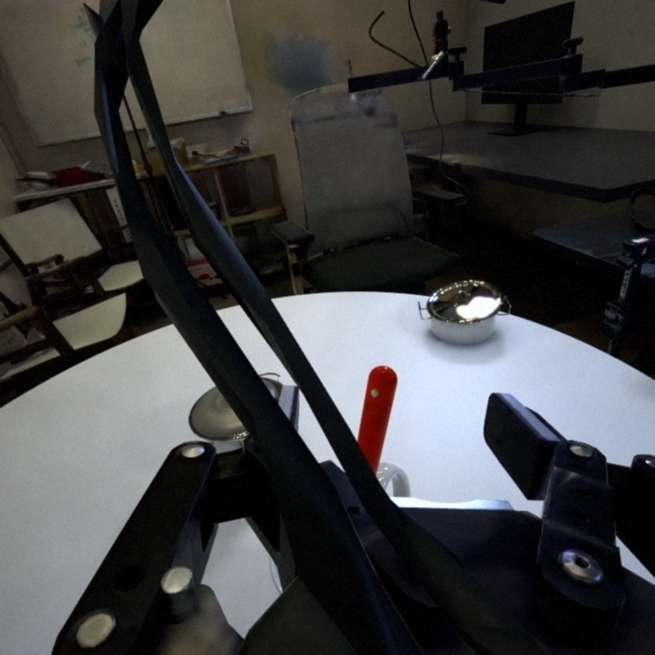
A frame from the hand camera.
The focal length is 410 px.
the steel lid at [455, 298] observed depth - 0.585 metres
the steel pot at [460, 336] horizontal side vs hand - right
fingertips to the steel pot at [460, 336] along approach axis - 0.379 metres
the red handled fork separation from fingertips - 0.076 metres
finger-to-surface at [408, 400] gap - 0.329 metres
gripper aim correction toward the surface at [581, 402] - right 0.255 metres, then down 0.125 metres
